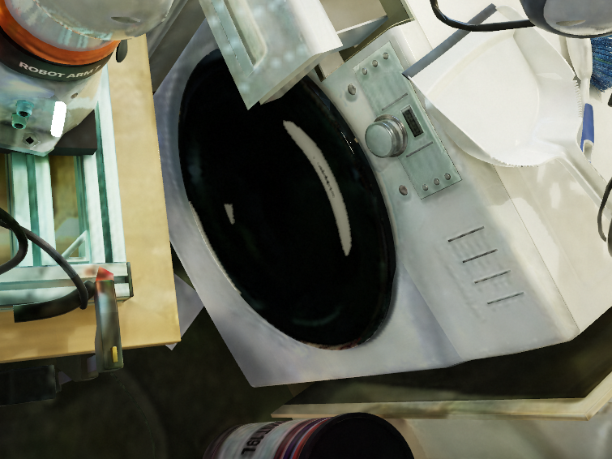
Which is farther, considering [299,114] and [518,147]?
[299,114]

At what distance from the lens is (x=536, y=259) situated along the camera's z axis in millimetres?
914

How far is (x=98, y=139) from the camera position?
2.711 feet

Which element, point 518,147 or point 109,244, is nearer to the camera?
point 109,244

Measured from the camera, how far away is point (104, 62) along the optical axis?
2.253 ft

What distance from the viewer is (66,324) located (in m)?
0.781

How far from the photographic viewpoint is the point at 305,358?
55.45 inches

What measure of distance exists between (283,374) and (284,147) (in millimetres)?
596

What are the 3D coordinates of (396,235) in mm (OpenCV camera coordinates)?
(131, 9, 1026)

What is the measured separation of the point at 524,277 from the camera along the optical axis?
906 mm

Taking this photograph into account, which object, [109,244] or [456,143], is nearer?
[109,244]

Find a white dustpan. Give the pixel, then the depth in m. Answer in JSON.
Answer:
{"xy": [472, 88], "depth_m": 0.934}

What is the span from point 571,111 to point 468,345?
35.5 cm

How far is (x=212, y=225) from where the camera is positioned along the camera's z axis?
55.32 inches

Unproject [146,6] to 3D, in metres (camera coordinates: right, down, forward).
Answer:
(-0.103, -0.145, 0.458)

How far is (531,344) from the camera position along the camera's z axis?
945 millimetres

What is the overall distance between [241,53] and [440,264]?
15.45 inches

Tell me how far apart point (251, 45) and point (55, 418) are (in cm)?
101.8
